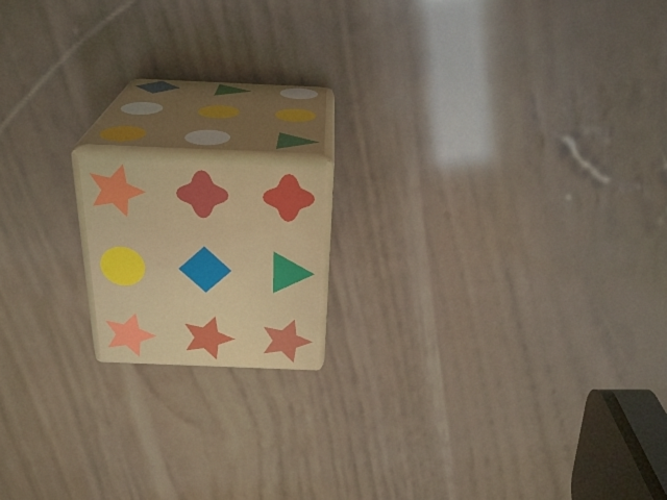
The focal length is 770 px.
Operator: Give me the direct distance from the multicoloured puzzle cube seen at (171, 166) to the spot at pixel (344, 130). Roughly is fine.
Robot: Around 0.07m
Operator: Give me the direct distance from the spot at pixel (537, 68) to the spot at pixel (438, 473). Roughly is fine.
Robot: Around 0.15m
Operator: Give me the direct distance from the spot at pixel (510, 129) to the spot at pixel (405, 458). Roughly is fine.
Robot: Around 0.13m
Operator: Give me the direct distance from the spot at pixel (329, 280) to the spot at pixel (283, 111). Roughly is fine.
Robot: Around 0.07m
